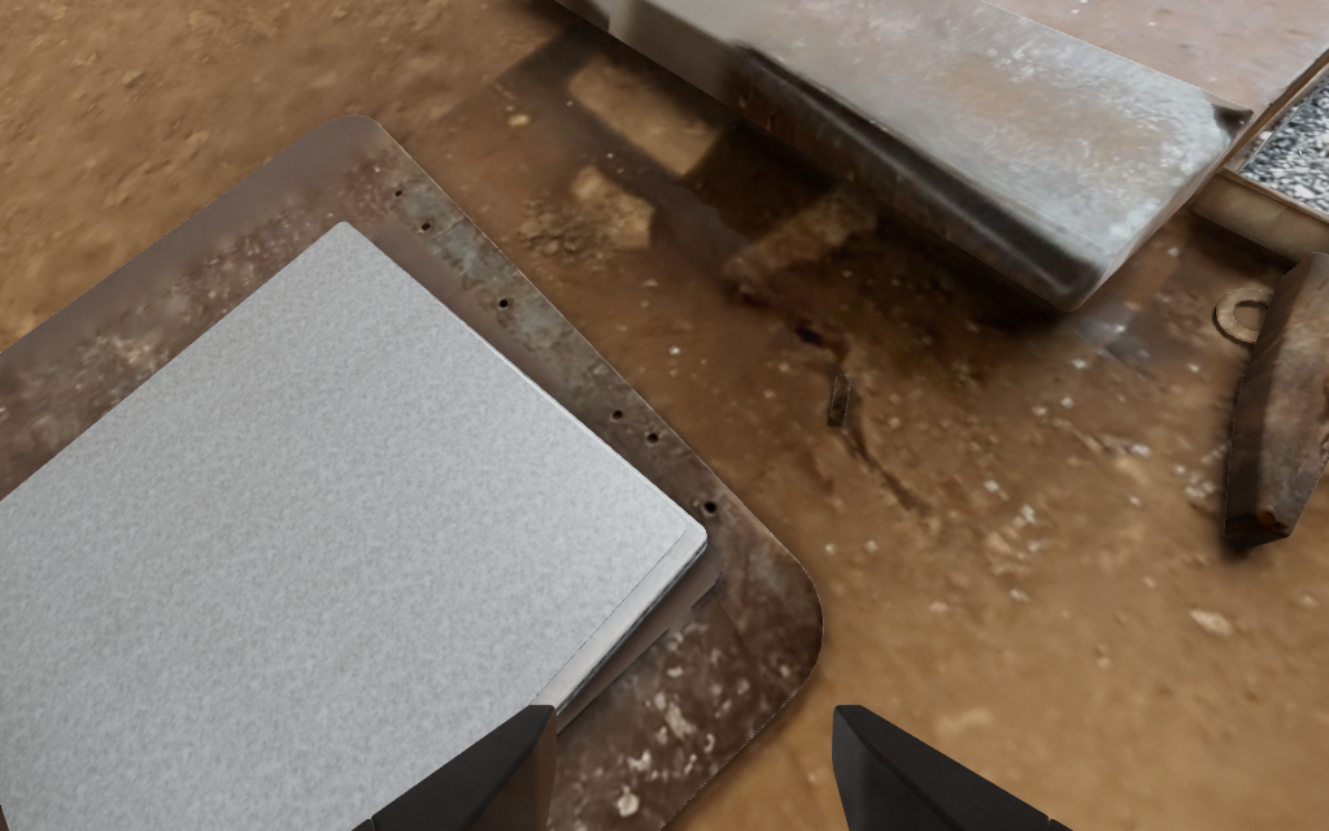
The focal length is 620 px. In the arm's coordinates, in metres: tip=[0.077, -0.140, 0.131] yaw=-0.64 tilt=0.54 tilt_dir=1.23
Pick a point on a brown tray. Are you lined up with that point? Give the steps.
Brown tray: pixel (1246, 204)
Where the gripper would land: (753, 719)
Error right in the picture ≈ 0.261 m
Error up in the picture ≈ 0.234 m
Picture right, in the arm's axes = (cos(yaw), sin(yaw)) = (cos(-0.64), sin(-0.64)) = (0.802, -0.597)
Picture up, in the arm's axes = (-sin(yaw), cos(yaw)) = (0.597, 0.802)
Move = error right × picture right + error up × picture up = 0.261 × (0.802, -0.597) + 0.234 × (0.597, 0.802) = (0.349, 0.032) m
New position = tip + move = (0.077, -0.140) + (0.349, 0.032) = (0.426, -0.108) m
Length of the move = √(0.349² + 0.032²) = 0.350 m
Lined up (within 0.02 m)? 0.350 ≥ 0.02, so no
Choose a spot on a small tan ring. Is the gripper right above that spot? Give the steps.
Small tan ring: pixel (1229, 300)
Where the gripper would land: (753, 719)
Error right in the picture ≈ 0.245 m
Error up in the picture ≈ 0.188 m
Picture right, in the arm's axes = (cos(yaw), sin(yaw)) = (cos(-0.64), sin(-0.64)) = (0.802, -0.597)
Picture up, in the arm's axes = (-sin(yaw), cos(yaw)) = (0.597, 0.802)
Move = error right × picture right + error up × picture up = 0.245 × (0.802, -0.597) + 0.188 × (0.597, 0.802) = (0.309, 0.005) m
New position = tip + move = (0.077, -0.140) + (0.309, 0.005) = (0.386, -0.135) m
Length of the move = √(0.309² + 0.005²) = 0.309 m
Lined up (within 0.02 m)? 0.309 ≥ 0.02, so no
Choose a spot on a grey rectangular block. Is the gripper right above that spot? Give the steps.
Grey rectangular block: pixel (1120, 138)
Where the gripper would land: (753, 719)
Error right in the picture ≈ 0.196 m
Error up in the picture ≈ 0.258 m
Picture right, in the arm's axes = (cos(yaw), sin(yaw)) = (cos(-0.64), sin(-0.64)) = (0.802, -0.597)
Picture up, in the arm's axes = (-sin(yaw), cos(yaw)) = (0.597, 0.802)
Move = error right × picture right + error up × picture up = 0.196 × (0.802, -0.597) + 0.258 × (0.597, 0.802) = (0.311, 0.090) m
New position = tip + move = (0.077, -0.140) + (0.311, 0.090) = (0.388, -0.050) m
Length of the move = √(0.311² + 0.090²) = 0.324 m
Lined up (within 0.02 m)? 0.324 ≥ 0.02, so no
